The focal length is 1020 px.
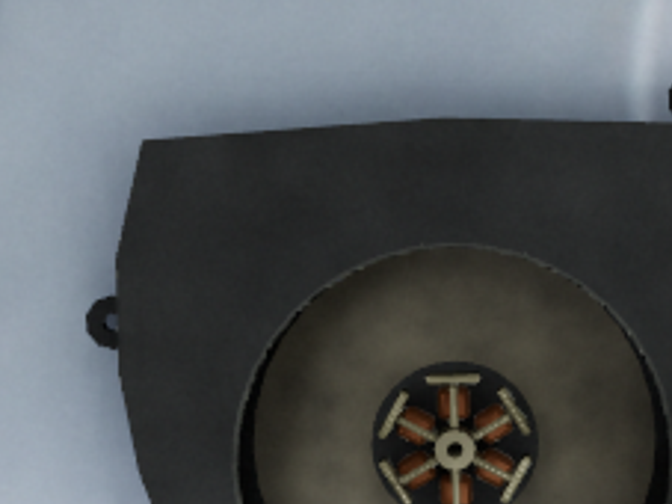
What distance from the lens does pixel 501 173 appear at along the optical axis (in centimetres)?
13.7

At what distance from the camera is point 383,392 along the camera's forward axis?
15.2 cm

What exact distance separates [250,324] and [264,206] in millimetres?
16

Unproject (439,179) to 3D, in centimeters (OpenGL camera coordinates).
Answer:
(1.4, 1.0, -13.8)

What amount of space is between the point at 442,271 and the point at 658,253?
3.2 centimetres

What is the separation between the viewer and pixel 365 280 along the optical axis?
15.0 centimetres

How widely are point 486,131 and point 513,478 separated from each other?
51mm

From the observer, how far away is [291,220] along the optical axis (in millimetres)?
141

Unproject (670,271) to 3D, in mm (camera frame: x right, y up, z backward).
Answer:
(46, -3, -135)

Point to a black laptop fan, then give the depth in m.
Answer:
(318, 318), 0.152 m

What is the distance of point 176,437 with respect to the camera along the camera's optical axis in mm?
146

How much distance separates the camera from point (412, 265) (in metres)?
0.15

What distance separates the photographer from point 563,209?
136mm

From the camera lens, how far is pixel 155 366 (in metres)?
0.14

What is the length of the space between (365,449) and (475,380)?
0.02 m
